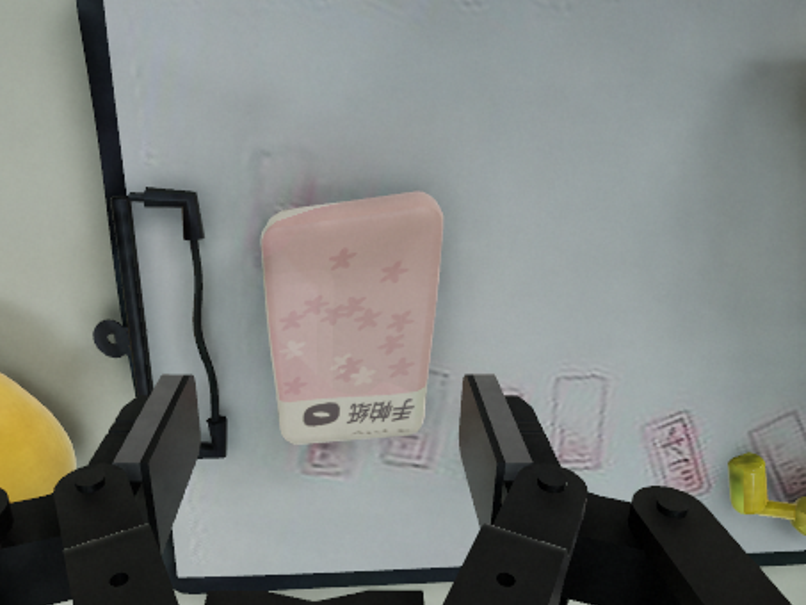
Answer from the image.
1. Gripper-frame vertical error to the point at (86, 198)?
32 mm up.
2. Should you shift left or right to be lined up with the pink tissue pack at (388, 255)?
Right.
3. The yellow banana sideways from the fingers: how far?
148 mm right.
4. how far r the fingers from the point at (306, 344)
46 mm.
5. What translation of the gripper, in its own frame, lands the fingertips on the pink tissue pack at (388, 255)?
16 mm right, then 23 mm up, then 47 mm forward.
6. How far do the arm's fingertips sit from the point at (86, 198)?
119 mm.
